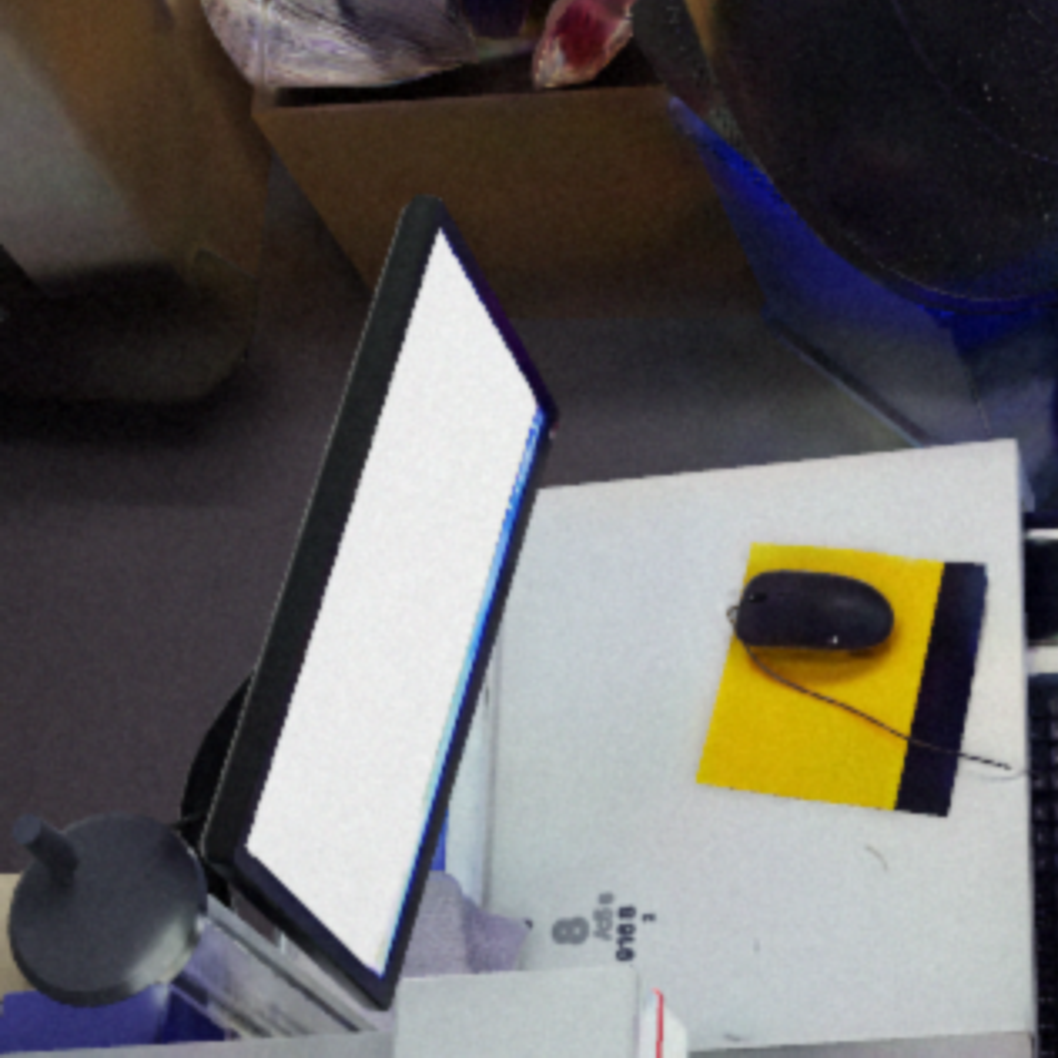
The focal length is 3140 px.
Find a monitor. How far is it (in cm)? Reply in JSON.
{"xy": [413, 614], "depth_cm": 197.8}
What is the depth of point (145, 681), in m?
3.278
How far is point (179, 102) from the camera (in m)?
3.297
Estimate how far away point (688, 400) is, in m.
3.302
